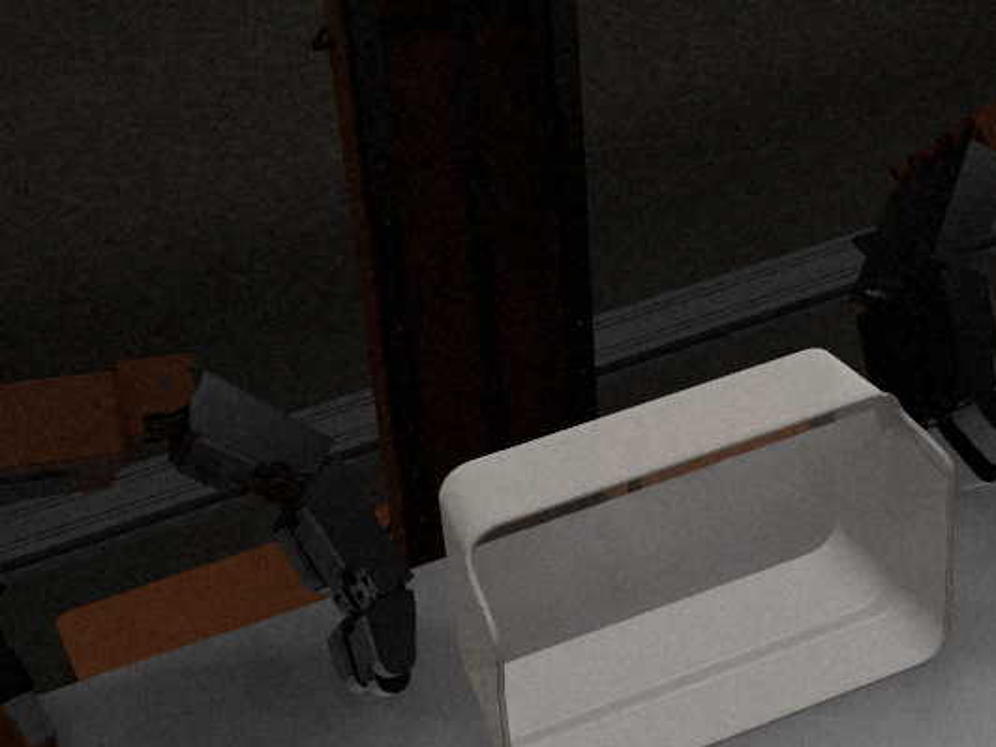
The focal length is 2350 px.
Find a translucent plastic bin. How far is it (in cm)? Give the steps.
Location: (831, 582)
Edges: (459, 647), (954, 483)
Apparent span = √((954 − 459)² + (647 − 483)²) = 521 px
Physical span ≈ 24.3 cm
Depth = focal length × physical span / apparent span = 2350 × 24.3 / 521 = 109.6 cm
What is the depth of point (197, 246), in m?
2.540
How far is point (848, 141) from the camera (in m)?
2.648
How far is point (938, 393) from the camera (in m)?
1.136
